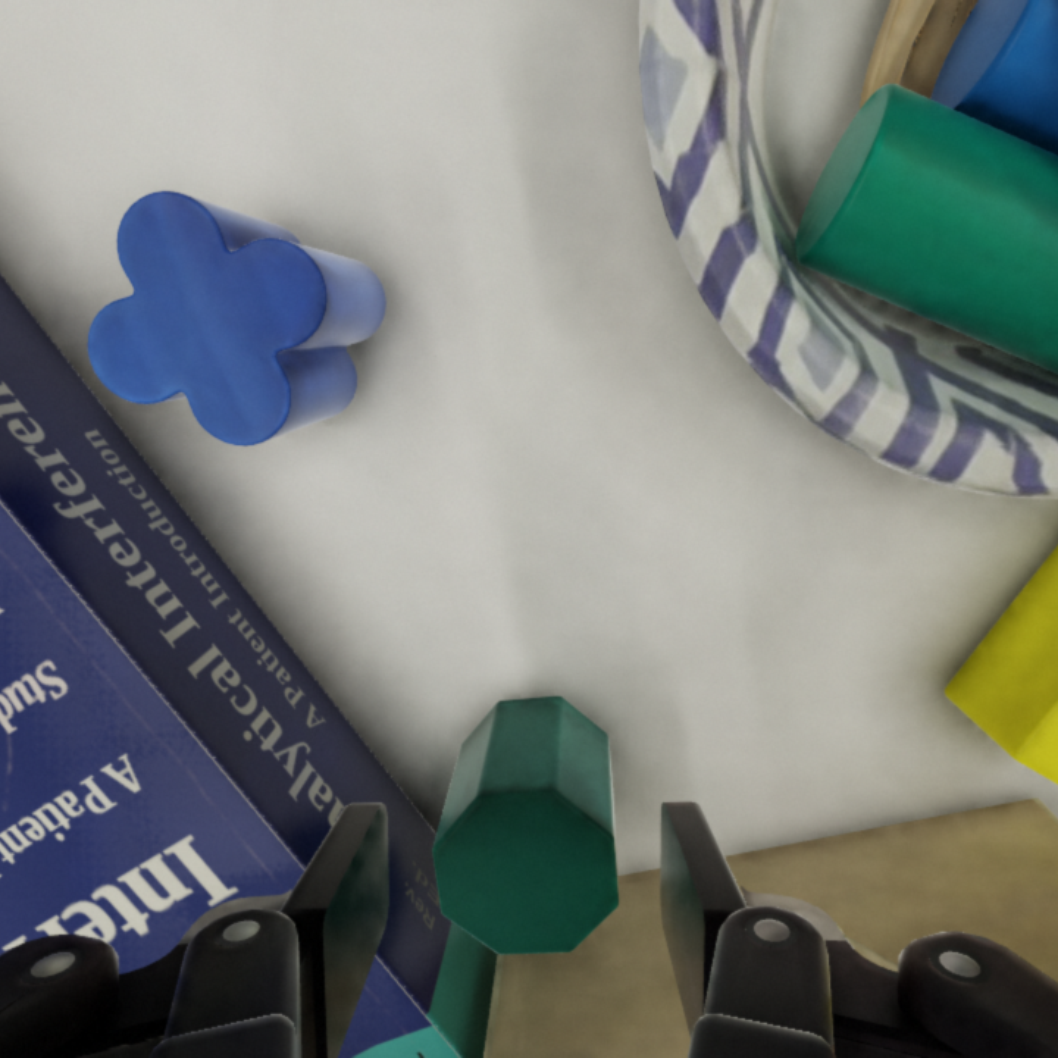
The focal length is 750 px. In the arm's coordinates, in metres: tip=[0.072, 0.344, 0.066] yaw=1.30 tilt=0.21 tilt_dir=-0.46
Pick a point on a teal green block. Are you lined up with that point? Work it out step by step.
Teal green block: at (544, 813)
Going straight down, the gripper lands at: (528, 800)
Offset right in the picture: about 0.004 m
Offset up in the picture: about -0.002 m
Picture right, in the arm's axes = (cos(yaw), sin(yaw)) = (cos(1.30), sin(1.30)) = (0.267, 0.964)
Picture up, in the arm's axes = (-sin(yaw), cos(yaw)) = (-0.964, 0.267)
Move = offset right * picture right + offset up * picture up = 0.004 * (0.267, 0.964) + (-0.002) * (-0.964, 0.267) = (0.003, 0.003) m
Goal = tip + move = (0.072, 0.344) + (0.003, 0.003) = (0.075, 0.347) m
Distance to move = sqrt(0.003^2 + 0.003^2) = 0.004 m
Lined up (within 0.02 m)? 0.004 < 0.02, so yes
